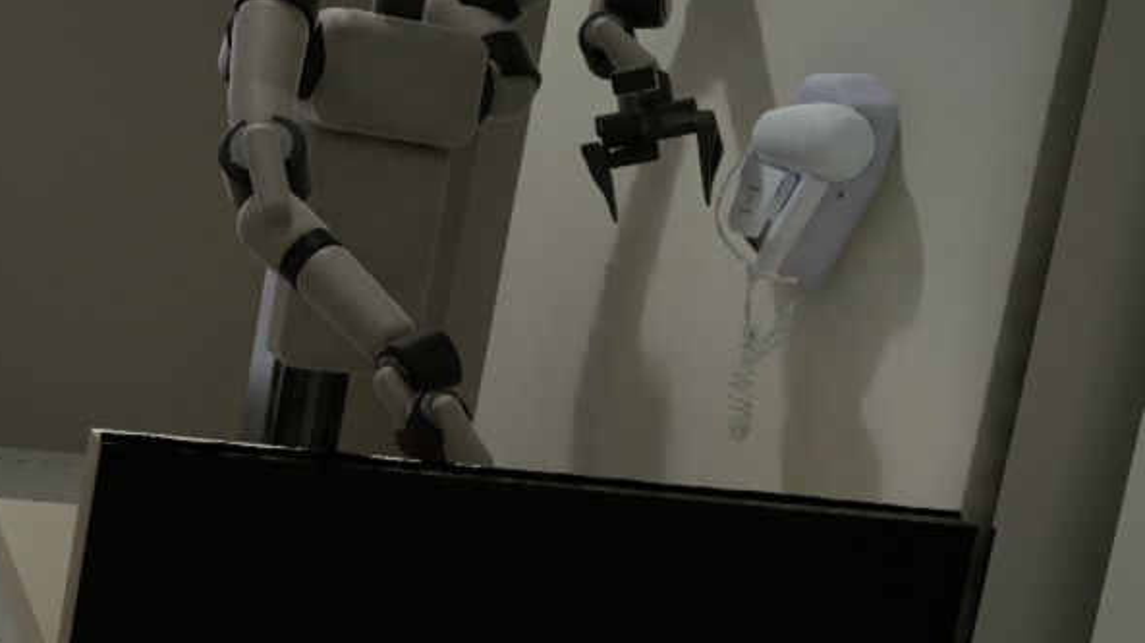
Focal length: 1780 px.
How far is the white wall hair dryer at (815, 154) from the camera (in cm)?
174.8
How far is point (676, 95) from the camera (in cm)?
215.4
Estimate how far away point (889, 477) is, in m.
1.682
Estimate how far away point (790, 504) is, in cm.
150.9
